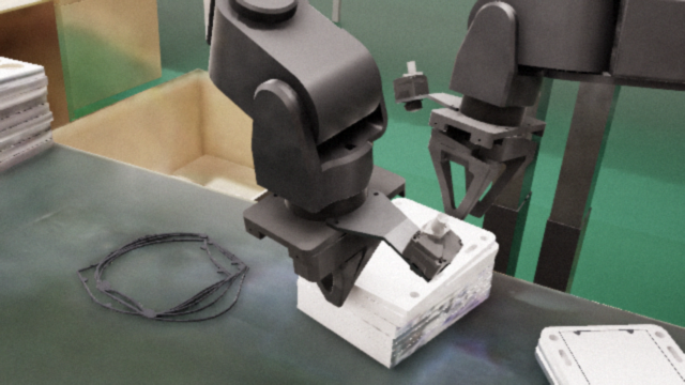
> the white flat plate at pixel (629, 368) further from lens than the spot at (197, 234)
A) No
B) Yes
A
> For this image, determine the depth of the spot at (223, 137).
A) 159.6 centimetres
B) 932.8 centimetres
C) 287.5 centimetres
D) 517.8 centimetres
A
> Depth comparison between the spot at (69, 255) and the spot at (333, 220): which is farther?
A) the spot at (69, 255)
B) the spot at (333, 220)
A
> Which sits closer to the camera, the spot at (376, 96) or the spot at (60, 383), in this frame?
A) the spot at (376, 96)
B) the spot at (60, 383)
A
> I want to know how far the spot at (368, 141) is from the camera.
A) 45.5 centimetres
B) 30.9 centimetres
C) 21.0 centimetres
A
